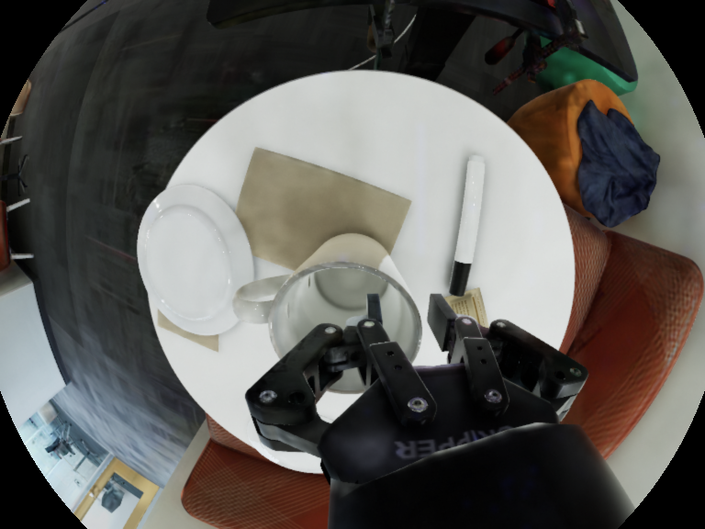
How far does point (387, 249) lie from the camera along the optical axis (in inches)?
9.95

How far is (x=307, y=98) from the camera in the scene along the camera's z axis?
0.218 meters

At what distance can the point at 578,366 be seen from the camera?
0.074 metres

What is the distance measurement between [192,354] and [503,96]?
1282 millimetres

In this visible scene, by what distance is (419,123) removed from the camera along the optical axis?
22.1cm

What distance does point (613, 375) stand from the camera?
0.398m

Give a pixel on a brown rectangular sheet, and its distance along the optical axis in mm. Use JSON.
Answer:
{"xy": [284, 232], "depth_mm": 252}

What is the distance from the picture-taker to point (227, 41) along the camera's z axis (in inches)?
29.42

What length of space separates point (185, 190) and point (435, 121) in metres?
0.277

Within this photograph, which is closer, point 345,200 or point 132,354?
point 345,200

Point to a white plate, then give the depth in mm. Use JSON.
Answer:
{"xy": [201, 247], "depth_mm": 247}

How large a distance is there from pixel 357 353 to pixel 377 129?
0.664 ft

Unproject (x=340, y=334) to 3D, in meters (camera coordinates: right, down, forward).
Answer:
(-0.006, 0.031, 0.113)

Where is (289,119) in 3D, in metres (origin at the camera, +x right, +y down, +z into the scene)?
(-0.063, -0.144, 0.224)

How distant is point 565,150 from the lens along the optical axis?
462 mm

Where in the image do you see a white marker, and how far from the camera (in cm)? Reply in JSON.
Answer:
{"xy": [470, 223], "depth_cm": 22.7}

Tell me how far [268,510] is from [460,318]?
1.000 metres

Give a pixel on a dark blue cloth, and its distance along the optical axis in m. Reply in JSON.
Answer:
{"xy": [613, 140], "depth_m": 0.375}

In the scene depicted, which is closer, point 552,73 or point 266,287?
point 266,287

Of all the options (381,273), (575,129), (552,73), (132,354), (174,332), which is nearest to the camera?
(381,273)

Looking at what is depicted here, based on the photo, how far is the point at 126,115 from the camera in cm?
82.5
